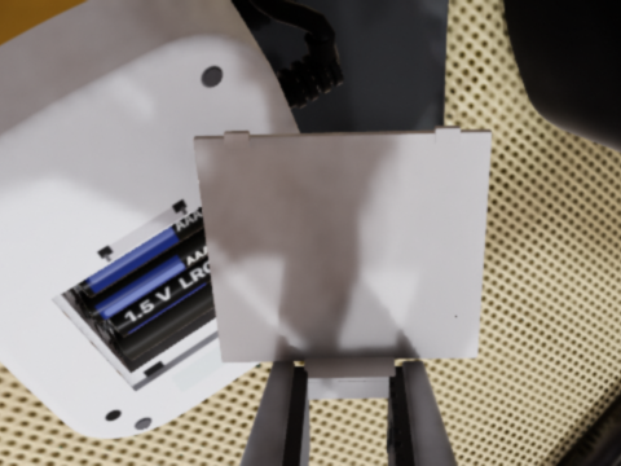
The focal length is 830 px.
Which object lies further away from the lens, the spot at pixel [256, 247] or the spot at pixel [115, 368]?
The spot at pixel [115, 368].
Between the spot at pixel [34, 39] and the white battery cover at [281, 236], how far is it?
7.2 cm.
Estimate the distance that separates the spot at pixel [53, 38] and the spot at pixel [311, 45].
6.5 cm.
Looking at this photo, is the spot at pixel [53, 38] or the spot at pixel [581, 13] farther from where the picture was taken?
The spot at pixel [581, 13].
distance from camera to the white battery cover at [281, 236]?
16.1 cm.
